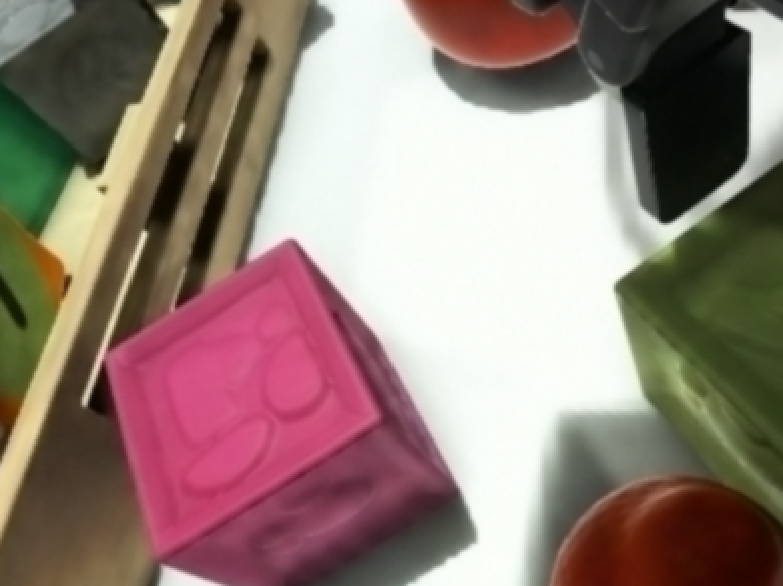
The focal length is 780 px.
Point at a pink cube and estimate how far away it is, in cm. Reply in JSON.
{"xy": [231, 400], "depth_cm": 16.7}
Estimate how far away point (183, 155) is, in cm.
24.1
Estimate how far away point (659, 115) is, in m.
0.129
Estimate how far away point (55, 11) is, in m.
0.274
